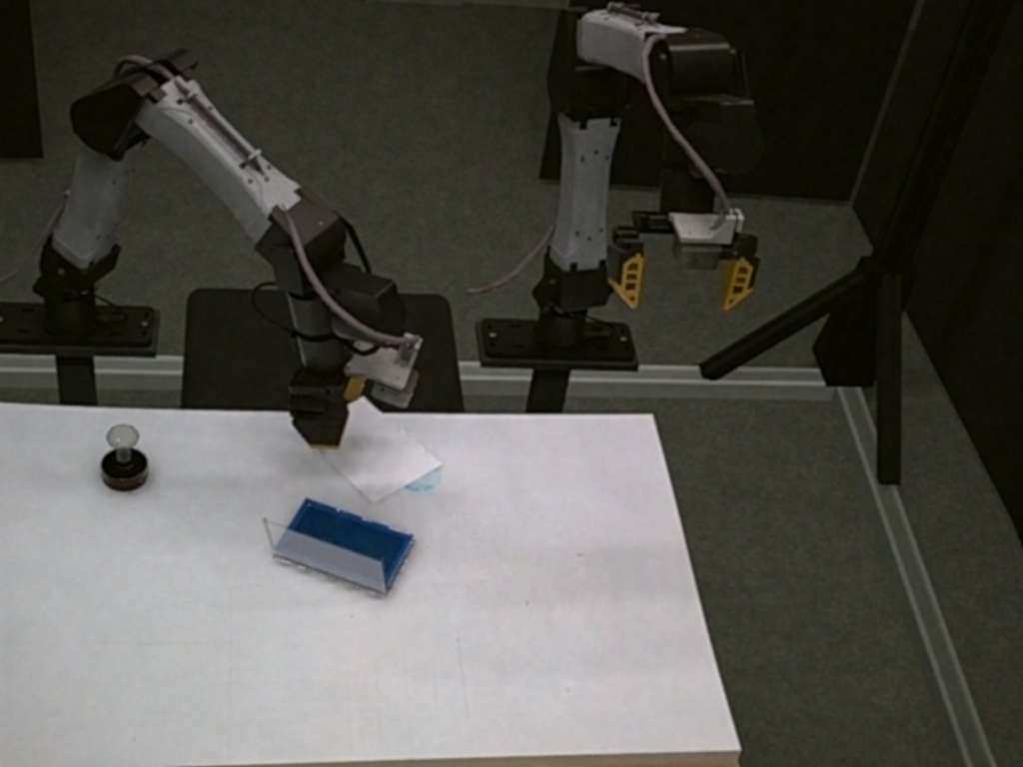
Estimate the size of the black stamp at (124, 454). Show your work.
Real span ≈ 7.2 cm
Edges: (124, 424), (124, 486)
Span in the image = 486 − 424 = 62 px
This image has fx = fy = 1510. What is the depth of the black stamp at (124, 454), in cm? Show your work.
Depth = focal length × real span / span in the image = 1510 × 7.2 / 62 = 175.4 cm
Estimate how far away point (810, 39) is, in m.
3.293
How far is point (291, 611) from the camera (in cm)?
161.8
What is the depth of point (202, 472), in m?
1.745
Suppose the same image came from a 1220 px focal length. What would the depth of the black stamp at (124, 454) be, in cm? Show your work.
Depth = focal length × real span / span in the image = 1220 × 7.2 / 62 = 141.7 cm
